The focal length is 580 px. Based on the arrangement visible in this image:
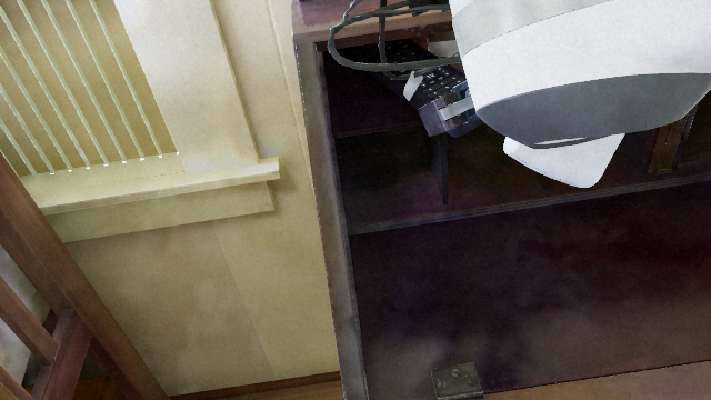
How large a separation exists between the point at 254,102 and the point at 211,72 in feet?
0.283

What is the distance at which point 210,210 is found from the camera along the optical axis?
1.028m

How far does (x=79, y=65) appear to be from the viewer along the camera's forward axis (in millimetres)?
902

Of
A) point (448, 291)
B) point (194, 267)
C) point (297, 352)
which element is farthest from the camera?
point (297, 352)

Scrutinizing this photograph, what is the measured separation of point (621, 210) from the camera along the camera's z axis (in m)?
0.667

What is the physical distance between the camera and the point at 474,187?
0.716 metres

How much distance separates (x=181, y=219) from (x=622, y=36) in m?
0.911

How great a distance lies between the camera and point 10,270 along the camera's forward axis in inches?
35.95

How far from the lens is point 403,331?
58.4 cm

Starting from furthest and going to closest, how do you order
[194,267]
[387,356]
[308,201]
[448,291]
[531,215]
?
1. [194,267]
2. [308,201]
3. [531,215]
4. [448,291]
5. [387,356]

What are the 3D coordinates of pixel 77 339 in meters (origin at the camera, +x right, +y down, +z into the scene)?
(-0.480, 0.240, 1.004)

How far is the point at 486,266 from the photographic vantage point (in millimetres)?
632

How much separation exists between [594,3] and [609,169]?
0.529m

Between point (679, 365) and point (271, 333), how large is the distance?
94.5 centimetres

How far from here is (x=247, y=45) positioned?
0.844m

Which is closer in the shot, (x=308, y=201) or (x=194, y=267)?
(x=308, y=201)

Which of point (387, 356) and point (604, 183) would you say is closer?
point (387, 356)

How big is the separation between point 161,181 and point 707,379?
80.6 centimetres

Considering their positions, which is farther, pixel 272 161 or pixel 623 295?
pixel 272 161

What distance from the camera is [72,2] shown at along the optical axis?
2.746ft

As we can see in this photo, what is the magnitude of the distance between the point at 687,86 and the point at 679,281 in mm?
403

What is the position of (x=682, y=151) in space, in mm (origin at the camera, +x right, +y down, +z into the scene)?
(396, -59, 706)

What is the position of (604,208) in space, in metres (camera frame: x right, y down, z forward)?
(0.288, 0.010, 0.673)
